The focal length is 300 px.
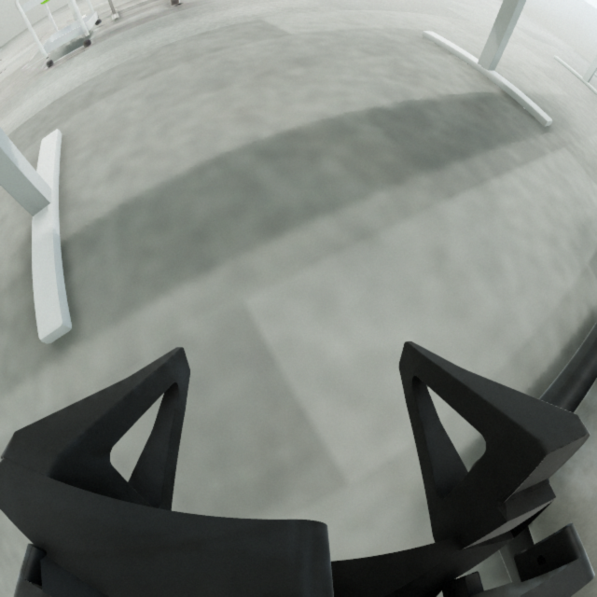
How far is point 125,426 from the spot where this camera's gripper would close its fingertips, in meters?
0.069

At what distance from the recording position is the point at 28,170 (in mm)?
330

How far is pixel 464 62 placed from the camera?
2.217 feet

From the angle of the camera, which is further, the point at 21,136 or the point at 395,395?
the point at 21,136

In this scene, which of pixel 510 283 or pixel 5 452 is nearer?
pixel 5 452

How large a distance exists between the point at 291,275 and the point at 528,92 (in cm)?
114.9

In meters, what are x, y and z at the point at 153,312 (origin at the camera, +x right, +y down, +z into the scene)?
(-0.192, 0.019, 0.360)

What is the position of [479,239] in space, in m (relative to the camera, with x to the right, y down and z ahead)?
(0.294, -0.096, 0.411)

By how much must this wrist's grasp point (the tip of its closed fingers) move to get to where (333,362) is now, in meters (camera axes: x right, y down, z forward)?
(0.043, 0.052, 0.228)

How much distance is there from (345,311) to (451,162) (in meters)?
0.372

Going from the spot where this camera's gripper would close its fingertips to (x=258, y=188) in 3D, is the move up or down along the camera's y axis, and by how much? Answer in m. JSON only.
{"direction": "up", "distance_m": 0.192}

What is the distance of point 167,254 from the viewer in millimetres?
390

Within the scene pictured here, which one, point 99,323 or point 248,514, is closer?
point 248,514

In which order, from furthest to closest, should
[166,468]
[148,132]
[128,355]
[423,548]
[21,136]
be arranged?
[21,136] → [148,132] → [128,355] → [166,468] → [423,548]

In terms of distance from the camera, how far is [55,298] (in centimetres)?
33.5

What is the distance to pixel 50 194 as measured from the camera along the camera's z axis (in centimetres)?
40.4

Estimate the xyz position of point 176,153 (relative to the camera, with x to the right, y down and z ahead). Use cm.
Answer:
(-22.1, -26.3, 46.2)

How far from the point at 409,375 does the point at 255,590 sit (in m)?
0.097

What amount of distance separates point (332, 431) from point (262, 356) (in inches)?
4.75

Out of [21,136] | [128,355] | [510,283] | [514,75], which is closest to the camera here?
[128,355]

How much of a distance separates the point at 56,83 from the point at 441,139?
133.9 centimetres

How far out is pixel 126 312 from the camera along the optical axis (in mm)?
359

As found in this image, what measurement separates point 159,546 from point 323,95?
69.0 cm

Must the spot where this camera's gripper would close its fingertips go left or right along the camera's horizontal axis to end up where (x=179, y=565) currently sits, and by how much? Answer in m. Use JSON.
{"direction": "left", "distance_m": 0.016}

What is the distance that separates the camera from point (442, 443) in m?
0.090

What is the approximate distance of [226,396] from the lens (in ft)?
1.074

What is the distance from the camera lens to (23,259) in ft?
1.272
